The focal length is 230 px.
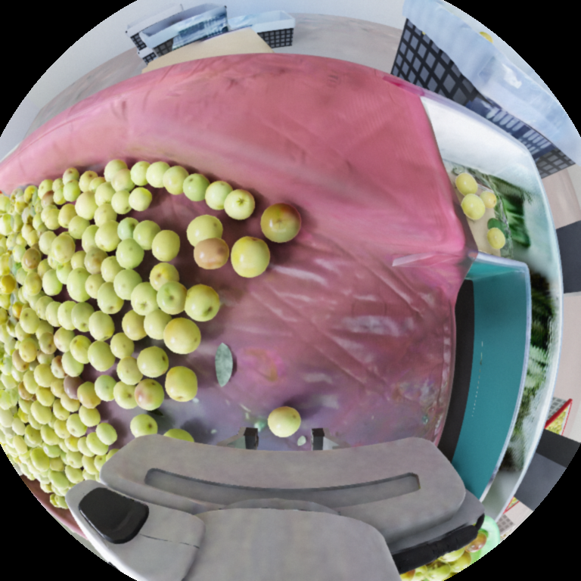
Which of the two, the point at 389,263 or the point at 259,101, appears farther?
the point at 389,263

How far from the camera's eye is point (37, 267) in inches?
7.12

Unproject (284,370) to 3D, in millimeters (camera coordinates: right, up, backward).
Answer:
(-6, -84, -227)

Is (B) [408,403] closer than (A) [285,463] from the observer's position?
No

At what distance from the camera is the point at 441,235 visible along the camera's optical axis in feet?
0.492

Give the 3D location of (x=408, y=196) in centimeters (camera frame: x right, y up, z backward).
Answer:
(9.1, 7.3, -14.9)

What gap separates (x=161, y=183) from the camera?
0.685ft

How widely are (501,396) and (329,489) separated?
299 mm

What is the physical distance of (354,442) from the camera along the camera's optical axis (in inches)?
8.88

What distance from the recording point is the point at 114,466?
0.064 meters

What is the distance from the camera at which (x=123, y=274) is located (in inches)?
7.38

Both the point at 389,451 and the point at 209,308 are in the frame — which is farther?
the point at 209,308

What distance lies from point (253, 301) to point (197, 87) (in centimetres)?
22.7

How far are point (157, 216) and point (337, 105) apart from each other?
22.7cm

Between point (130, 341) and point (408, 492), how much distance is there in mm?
269

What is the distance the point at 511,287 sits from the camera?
7.62 inches

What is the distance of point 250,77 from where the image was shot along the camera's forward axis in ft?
0.456
